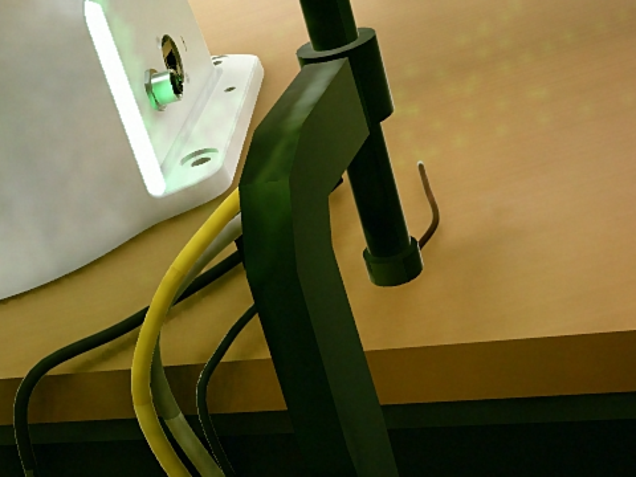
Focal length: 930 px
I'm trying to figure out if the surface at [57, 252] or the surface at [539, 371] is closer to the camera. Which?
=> surface at [539, 371]
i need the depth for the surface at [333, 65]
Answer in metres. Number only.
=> 0.234
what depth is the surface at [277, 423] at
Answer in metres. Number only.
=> 0.264
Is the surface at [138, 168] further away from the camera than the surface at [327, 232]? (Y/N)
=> Y
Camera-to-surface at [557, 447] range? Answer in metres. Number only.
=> 0.237
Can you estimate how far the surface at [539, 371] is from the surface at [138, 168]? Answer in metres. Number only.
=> 0.178
